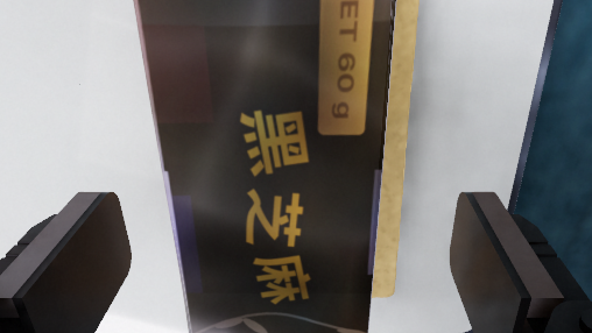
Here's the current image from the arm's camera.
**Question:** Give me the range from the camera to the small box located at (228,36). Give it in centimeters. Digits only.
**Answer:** 9.2

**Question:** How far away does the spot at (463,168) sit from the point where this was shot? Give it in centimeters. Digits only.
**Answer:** 16.9

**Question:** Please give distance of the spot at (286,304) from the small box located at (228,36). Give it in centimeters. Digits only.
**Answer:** 6.6

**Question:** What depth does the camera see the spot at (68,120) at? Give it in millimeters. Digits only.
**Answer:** 167

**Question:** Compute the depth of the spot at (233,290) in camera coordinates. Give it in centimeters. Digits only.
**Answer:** 11.8

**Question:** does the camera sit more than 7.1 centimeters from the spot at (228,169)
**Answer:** yes

